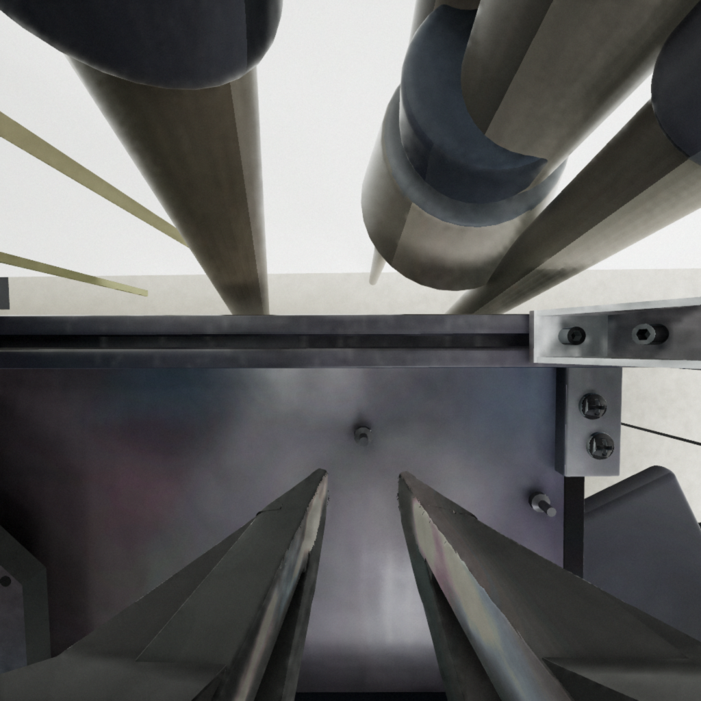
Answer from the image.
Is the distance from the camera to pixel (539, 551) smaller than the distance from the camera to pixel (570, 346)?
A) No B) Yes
A
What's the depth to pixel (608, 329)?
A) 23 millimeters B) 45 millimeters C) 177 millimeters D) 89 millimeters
D
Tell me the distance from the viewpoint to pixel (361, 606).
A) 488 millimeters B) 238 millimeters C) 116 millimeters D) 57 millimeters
C
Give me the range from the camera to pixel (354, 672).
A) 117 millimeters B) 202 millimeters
A
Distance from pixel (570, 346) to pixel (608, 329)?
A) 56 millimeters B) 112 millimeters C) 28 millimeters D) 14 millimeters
D
